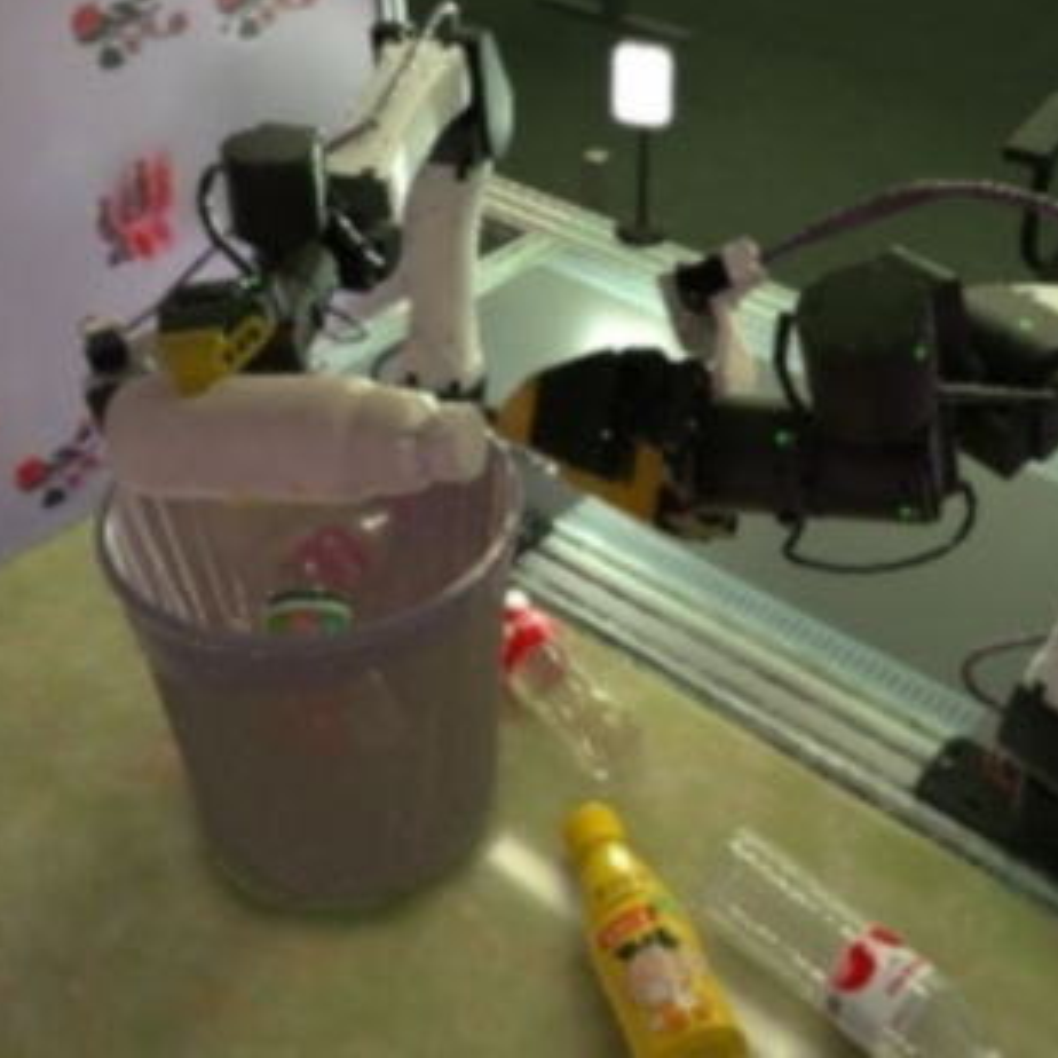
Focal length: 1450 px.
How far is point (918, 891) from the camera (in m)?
1.02
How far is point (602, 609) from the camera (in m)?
1.25
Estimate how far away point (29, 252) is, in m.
1.27
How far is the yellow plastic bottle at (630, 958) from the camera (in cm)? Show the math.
Physical span ≈ 6.5 cm
Edge pixels: (597, 975), (689, 930)
Span in pixels = √((689 - 597)² + (975 - 930)²) = 102 px
Depth = focal length · physical span / span in pixels = 1450 · 6.5 / 102 = 92.4 cm
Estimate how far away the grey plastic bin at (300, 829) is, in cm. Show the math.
Physical span ≈ 20.6 cm
Edge pixels: (195, 804), (497, 728)
Span in pixels = √((497 - 195)² + (804 - 728)²) = 311 px
Depth = focal length · physical span / span in pixels = 1450 · 20.6 / 311 = 96.0 cm
